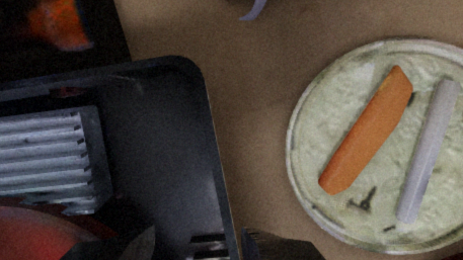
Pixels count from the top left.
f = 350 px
Report the longest visible dimension of the orange stick at (364, 130). around 91 millimetres
width of the orange stick at (364, 130)? About 23 millimetres.
distance the pale grey cylinder at (436, 131) and the orange stick at (364, 130) I'd say 45 millimetres.
